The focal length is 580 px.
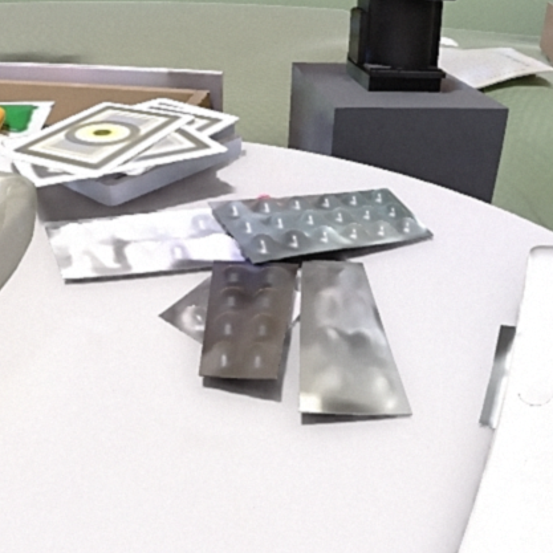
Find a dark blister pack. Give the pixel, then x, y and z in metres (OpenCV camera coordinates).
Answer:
(245, 352), at (-0.008, 0.020, 0.150)

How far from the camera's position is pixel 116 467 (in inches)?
4.85

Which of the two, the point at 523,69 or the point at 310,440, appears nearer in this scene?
the point at 310,440

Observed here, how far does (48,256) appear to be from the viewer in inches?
7.60

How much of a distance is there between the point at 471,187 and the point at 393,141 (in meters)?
0.082

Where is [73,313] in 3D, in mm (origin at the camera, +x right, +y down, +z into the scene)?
(-61, 13, 168)

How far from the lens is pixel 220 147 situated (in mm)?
237

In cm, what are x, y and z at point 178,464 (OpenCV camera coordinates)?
(-2.1, 4.4, 12.6)

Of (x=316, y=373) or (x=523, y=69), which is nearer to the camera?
(x=316, y=373)

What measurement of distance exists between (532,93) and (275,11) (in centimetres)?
63.1

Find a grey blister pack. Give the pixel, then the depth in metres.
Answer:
(326, 220), 0.221 metres

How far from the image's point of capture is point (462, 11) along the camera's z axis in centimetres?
116.2

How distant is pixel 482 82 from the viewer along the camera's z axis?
2.330 feet

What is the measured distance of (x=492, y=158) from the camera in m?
0.418

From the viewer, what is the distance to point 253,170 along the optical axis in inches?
10.64

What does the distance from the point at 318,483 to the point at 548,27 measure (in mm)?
1037

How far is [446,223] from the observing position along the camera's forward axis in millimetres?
234

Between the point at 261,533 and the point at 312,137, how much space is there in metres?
0.364
